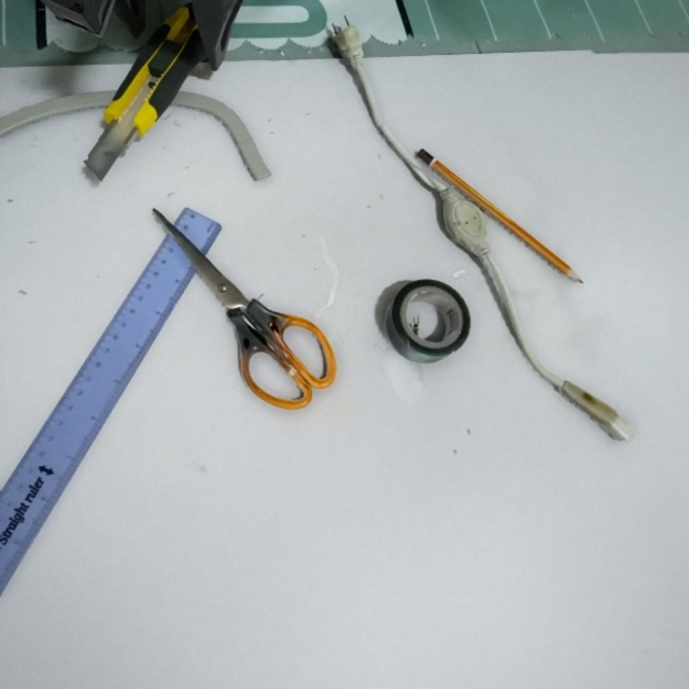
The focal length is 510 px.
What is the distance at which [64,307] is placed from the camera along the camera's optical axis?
0.330 m

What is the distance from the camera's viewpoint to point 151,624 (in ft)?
0.939

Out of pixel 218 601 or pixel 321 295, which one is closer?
pixel 218 601

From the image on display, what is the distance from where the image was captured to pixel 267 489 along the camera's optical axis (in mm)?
319

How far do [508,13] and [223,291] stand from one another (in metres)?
0.400

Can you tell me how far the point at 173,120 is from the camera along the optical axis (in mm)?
386

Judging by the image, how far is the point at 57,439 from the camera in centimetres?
30.4

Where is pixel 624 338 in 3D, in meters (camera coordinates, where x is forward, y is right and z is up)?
(0.400, 0.221, 0.005)

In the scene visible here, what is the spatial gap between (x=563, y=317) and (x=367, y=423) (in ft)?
0.592

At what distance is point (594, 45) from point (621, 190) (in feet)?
0.549

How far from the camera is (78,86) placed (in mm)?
380

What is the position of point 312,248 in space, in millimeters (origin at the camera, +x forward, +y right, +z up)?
(375, -23, 71)

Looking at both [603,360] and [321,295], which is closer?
[321,295]

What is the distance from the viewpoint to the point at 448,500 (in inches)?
13.27

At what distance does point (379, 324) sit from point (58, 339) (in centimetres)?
21.2

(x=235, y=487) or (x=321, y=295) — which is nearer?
(x=235, y=487)

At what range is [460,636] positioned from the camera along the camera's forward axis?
1.028 ft
